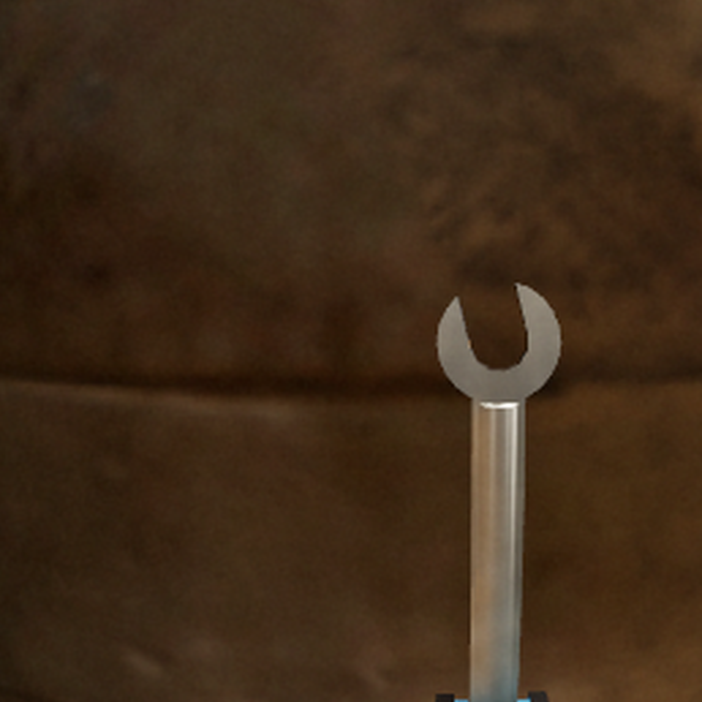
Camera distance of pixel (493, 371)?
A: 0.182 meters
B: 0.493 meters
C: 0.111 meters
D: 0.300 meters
C

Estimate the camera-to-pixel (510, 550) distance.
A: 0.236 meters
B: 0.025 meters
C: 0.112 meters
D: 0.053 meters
C

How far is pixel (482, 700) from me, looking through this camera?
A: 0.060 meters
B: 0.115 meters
B

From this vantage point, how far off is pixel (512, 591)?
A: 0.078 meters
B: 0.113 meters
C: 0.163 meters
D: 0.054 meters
B

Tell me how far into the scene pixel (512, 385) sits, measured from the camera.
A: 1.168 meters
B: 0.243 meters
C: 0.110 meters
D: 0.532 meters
C

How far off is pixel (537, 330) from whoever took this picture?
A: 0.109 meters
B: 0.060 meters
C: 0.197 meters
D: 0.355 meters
A

